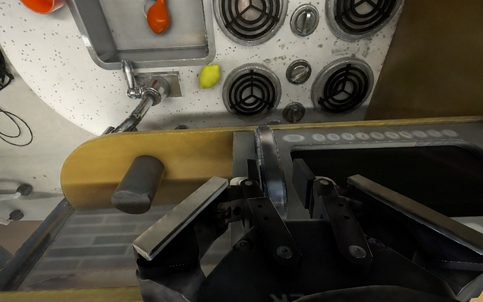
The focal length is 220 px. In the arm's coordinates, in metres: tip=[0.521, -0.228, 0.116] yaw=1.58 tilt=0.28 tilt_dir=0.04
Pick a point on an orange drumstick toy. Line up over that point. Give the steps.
Orange drumstick toy: at (158, 12)
Where the gripper would land: (266, 132)
Error right in the picture ≈ -0.183 m
Error up in the picture ≈ 0.074 m
Picture right, in the arm's axes = (cos(yaw), sin(yaw)) = (cos(1.58), sin(1.58)) = (-0.009, 1.000)
Picture up, in the arm's axes = (-sin(yaw), cos(yaw)) = (-1.000, -0.009)
Move = error right × picture right + error up × picture up = -0.183 × (-0.009, 1.000) + 0.074 × (-1.000, -0.009) = (-0.072, -0.184) m
Target = tip + move = (0.521, -0.228) + (-0.072, -0.184) = (0.449, -0.412) m
Distance to move = √((-0.072)² + (-0.184)²) = 0.198 m
Lined up before the move (within 0.02 m)? 0.198 ≥ 0.02, so no
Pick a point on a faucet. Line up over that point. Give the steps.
Faucet: at (123, 128)
Where the gripper would land: (266, 132)
Error right in the picture ≈ -0.203 m
Error up in the picture ≈ -0.057 m
Picture right, in the arm's axes = (cos(yaw), sin(yaw)) = (cos(1.58), sin(1.58)) = (-0.009, 1.000)
Picture up, in the arm's axes = (-sin(yaw), cos(yaw)) = (-1.000, -0.009)
Move = error right × picture right + error up × picture up = -0.203 × (-0.009, 1.000) + (-0.057) × (-1.000, -0.009) = (0.059, -0.202) m
Target = tip + move = (0.521, -0.228) + (0.059, -0.202) = (0.580, -0.430) m
Distance to move = √(0.059² + (-0.202)²) = 0.210 m
Lined up before the move (within 0.02 m)? 0.210 ≥ 0.02, so no
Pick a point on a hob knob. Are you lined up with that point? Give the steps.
Hob knob: at (303, 22)
Where the gripper would land: (266, 132)
Error right in the picture ≈ 0.095 m
Error up in the picture ≈ 0.063 m
Picture right, in the arm's axes = (cos(yaw), sin(yaw)) = (cos(1.58), sin(1.58)) = (-0.009, 1.000)
Picture up, in the arm's axes = (-sin(yaw), cos(yaw)) = (-1.000, -0.009)
Move = error right × picture right + error up × picture up = 0.095 × (-0.009, 1.000) + 0.063 × (-1.000, -0.009) = (-0.064, 0.094) m
Target = tip + move = (0.521, -0.228) + (-0.064, 0.094) = (0.457, -0.134) m
Distance to move = √((-0.064)² + 0.094²) = 0.114 m
Lined up (within 0.02 m)? 0.114 ≥ 0.02, so no
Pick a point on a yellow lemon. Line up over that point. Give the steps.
Yellow lemon: at (209, 78)
Where the gripper would land: (266, 132)
Error right in the picture ≈ -0.083 m
Error up in the picture ≈ -0.030 m (measured in the arm's xy plane; from this camera angle, the point appears above the landing spot)
Picture right, in the arm's axes = (cos(yaw), sin(yaw)) = (cos(1.58), sin(1.58)) = (-0.009, 1.000)
Picture up, in the arm's axes = (-sin(yaw), cos(yaw)) = (-1.000, -0.009)
Move = error right × picture right + error up × picture up = -0.083 × (-0.009, 1.000) + (-0.030) × (-1.000, -0.009) = (0.031, -0.083) m
Target = tip + move = (0.521, -0.228) + (0.031, -0.083) = (0.552, -0.311) m
Distance to move = √(0.031² + (-0.083)²) = 0.089 m
Lined up before the move (within 0.02 m)? 0.089 ≥ 0.02, so no
